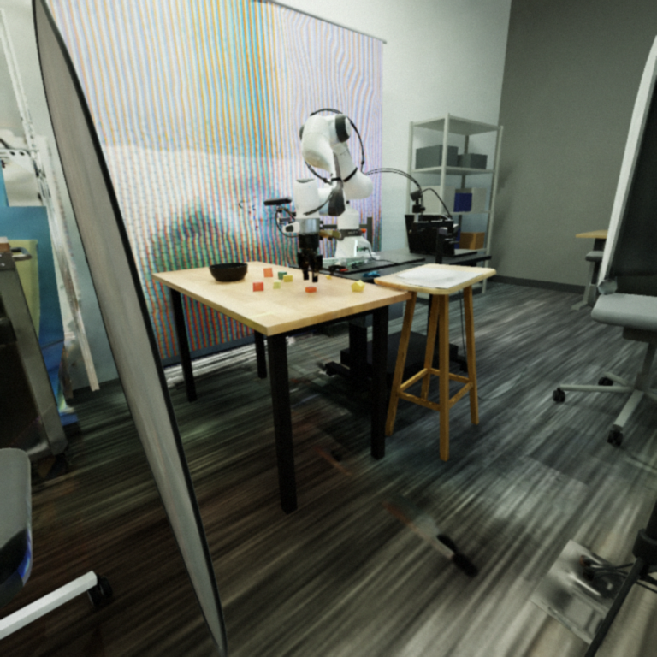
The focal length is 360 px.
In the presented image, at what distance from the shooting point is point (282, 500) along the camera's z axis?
50.40 inches

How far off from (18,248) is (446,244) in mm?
2100

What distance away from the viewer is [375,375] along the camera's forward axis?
4.697 ft

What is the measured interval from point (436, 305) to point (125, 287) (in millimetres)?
1374

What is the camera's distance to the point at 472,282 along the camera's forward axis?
1374mm

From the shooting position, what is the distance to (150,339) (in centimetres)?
49.8

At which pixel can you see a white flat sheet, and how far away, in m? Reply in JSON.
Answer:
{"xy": [453, 278], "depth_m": 1.374}

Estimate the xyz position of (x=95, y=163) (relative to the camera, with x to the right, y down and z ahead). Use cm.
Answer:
(-36.8, -26.0, 57.2)

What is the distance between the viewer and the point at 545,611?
3.141ft

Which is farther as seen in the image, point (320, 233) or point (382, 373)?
point (382, 373)

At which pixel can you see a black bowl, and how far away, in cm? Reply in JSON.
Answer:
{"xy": [238, 271], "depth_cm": 156.0}

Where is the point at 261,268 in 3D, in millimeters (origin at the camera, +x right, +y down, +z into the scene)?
(-361, -324, 1948)

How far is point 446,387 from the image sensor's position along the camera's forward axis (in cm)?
146.9

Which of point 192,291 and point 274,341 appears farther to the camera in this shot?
point 192,291

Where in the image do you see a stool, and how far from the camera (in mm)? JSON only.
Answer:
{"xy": [443, 310], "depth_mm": 1415}

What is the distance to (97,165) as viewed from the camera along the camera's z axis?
21.98 inches

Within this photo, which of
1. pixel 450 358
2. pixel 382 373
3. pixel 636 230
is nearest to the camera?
pixel 636 230

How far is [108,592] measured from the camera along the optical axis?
0.999 meters

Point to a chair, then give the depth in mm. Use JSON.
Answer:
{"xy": [624, 307], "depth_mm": 1622}

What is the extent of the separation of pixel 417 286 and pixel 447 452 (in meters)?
0.746

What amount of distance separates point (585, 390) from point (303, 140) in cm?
182.4
